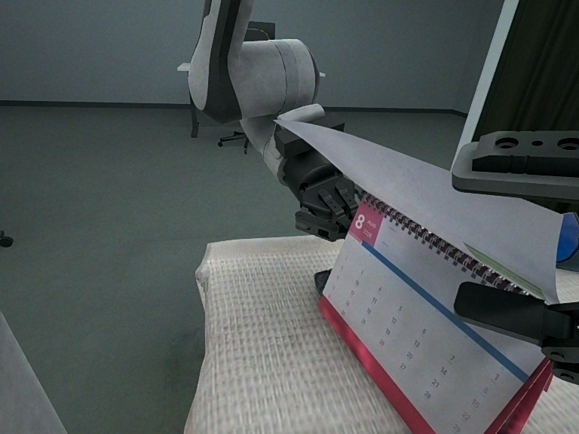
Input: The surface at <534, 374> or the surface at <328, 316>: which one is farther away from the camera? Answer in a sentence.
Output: The surface at <328, 316> is more distant.
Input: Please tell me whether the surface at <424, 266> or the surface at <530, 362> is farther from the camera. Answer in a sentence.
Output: The surface at <424, 266> is further.
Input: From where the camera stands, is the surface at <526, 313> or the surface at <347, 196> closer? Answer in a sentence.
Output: The surface at <526, 313> is nearer the lens.
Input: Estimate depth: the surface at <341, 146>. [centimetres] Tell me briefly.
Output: Somewhere near 21.6 cm.
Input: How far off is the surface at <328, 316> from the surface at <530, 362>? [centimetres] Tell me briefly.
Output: About 21.2 cm.
